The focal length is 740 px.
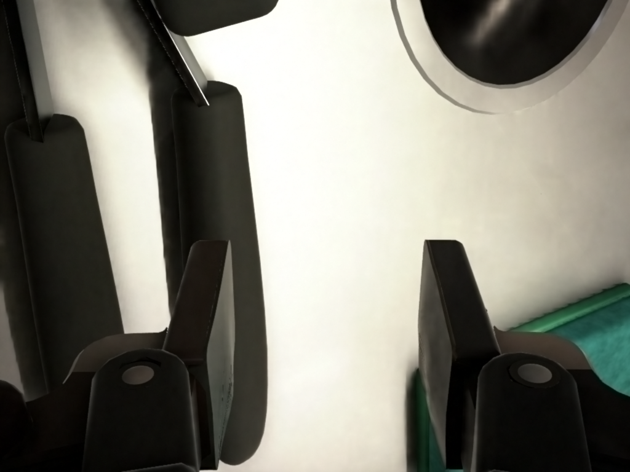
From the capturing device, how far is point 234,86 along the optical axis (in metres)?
0.178

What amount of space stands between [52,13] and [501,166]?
14.7 centimetres

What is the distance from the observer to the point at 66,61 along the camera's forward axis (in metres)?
0.168

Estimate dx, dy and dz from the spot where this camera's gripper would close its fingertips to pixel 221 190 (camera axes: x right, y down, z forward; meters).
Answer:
(-0.024, -0.020, 0.042)

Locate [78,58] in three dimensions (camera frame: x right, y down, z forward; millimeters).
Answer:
(-54, -41, 169)

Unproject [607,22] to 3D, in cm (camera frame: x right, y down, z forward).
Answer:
(9.5, -6.9, 24.0)

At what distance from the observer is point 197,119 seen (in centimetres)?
17.1

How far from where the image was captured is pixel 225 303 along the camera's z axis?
0.397 ft

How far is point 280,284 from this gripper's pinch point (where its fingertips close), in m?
0.086

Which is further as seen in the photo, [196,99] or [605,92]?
[605,92]

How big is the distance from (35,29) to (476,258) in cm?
16.2

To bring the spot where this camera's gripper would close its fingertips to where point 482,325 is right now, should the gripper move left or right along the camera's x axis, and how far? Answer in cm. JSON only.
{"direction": "right", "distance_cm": 2.2}

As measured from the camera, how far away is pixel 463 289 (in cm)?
11.4

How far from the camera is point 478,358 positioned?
0.100 m

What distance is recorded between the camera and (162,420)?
83 mm

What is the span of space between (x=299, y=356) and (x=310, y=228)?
4.5 centimetres

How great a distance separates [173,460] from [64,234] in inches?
3.86

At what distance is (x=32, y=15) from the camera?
0.498 feet

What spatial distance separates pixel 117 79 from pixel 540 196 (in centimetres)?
15.4

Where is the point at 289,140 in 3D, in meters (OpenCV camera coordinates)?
(-0.007, -0.026, 0.204)

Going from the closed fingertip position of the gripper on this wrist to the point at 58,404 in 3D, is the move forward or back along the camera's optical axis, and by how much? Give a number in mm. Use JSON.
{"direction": "back", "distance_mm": 44}

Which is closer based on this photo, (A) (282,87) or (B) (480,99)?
(A) (282,87)

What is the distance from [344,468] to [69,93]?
167 mm

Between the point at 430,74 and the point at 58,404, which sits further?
the point at 430,74

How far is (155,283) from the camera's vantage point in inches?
7.96

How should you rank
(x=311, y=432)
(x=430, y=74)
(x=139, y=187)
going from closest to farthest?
(x=139, y=187) → (x=430, y=74) → (x=311, y=432)

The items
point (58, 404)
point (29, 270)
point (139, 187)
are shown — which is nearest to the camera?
point (58, 404)
